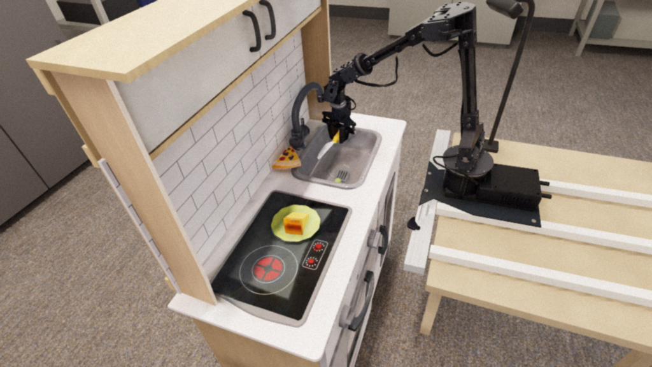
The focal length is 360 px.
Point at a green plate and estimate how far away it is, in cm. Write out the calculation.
Pixel: (312, 222)
Edge pixels: (272, 223), (319, 223)
Apparent span = 319 - 272 = 47 px
Actual span ≈ 9.7 cm
Distance from the camera = focal length · actual span / apparent span = 360 · 9.7 / 47 = 74.3 cm
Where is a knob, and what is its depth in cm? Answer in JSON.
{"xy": [346, 309], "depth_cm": 63.0}
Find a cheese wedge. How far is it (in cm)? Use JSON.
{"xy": [297, 224], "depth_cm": 69.6}
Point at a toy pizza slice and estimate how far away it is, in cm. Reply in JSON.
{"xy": [290, 155], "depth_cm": 89.3}
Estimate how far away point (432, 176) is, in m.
0.852
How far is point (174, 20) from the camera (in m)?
0.410
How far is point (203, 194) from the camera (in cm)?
64.0
